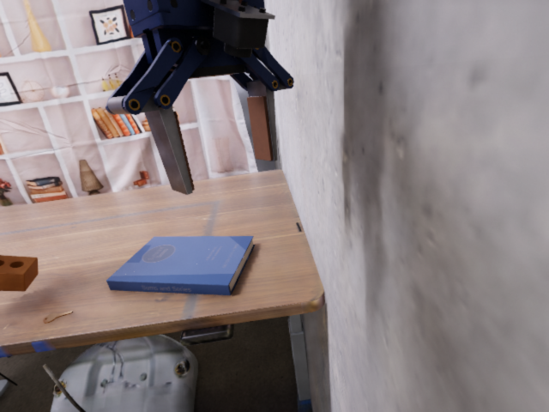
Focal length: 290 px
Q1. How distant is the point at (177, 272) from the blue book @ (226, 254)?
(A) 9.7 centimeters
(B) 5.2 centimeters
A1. (A) 9.7 centimeters

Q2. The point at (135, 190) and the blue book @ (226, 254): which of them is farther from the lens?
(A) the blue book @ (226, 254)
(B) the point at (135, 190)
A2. (B) the point at (135, 190)

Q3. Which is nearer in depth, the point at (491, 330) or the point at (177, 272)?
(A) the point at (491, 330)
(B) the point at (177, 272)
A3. (A) the point at (491, 330)

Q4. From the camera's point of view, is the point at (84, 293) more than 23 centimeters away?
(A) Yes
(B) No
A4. (A) Yes

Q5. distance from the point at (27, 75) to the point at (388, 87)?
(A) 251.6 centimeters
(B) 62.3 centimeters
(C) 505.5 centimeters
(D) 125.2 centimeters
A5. (D) 125.2 centimeters

